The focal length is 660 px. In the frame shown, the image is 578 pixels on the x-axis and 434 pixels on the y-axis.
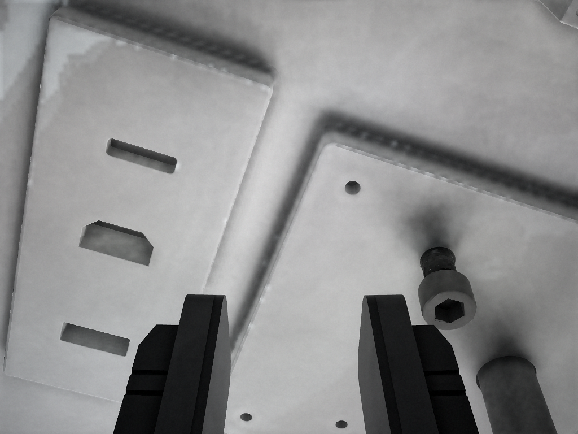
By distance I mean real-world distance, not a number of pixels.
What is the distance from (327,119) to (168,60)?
0.040 meters

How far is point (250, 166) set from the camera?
0.545 ft

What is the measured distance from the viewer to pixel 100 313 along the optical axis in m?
0.185

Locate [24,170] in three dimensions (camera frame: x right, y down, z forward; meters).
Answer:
(-0.068, -0.012, 0.169)

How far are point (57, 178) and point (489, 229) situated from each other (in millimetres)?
108

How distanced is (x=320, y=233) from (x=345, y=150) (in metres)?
0.025

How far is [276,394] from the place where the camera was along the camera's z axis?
20.1 centimetres

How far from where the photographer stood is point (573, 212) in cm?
16.5

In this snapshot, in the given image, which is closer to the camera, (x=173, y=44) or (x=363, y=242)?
(x=173, y=44)

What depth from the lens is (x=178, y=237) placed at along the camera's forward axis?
169 millimetres

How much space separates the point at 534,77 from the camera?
0.494ft

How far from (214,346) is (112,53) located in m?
0.073

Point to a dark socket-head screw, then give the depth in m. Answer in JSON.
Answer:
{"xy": [447, 289], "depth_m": 0.152}

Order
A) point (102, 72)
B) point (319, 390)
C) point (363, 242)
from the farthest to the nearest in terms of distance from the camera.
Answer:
point (319, 390), point (363, 242), point (102, 72)

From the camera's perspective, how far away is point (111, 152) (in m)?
0.158

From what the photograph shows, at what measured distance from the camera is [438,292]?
0.152 m

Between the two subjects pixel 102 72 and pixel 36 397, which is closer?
pixel 102 72

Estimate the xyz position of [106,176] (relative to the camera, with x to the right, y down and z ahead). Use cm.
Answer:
(-4.4, -1.0, 16.0)
